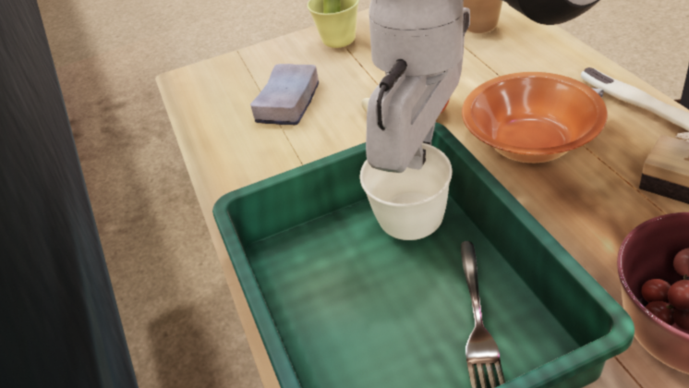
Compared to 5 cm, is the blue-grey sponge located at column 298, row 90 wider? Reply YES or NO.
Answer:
YES.
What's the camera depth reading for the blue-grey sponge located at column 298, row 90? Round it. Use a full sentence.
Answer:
The camera sees the blue-grey sponge located at column 298, row 90 at a depth of 92 cm.
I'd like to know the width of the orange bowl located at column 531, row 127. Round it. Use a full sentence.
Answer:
The orange bowl located at column 531, row 127 measures 16 cm across.
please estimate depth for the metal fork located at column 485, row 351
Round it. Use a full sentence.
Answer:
The camera sees the metal fork located at column 485, row 351 at a depth of 59 cm.
